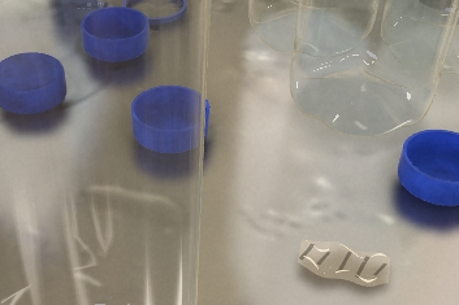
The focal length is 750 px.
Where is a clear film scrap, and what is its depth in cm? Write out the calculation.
Location: (368, 270)
Endpoints: (299, 252), (389, 272)
Span in pixels = √((389 − 299)² + (272 − 252)²) = 92 px
Physical span ≈ 2.8 cm
Distance = focal length × physical span / span in pixels = 750 × 2.8 / 92 = 22.8 cm
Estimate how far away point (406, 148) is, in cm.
26.0
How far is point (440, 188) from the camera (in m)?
0.250
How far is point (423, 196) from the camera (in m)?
0.255
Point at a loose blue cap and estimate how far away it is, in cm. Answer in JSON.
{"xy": [425, 165], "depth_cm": 26.9}
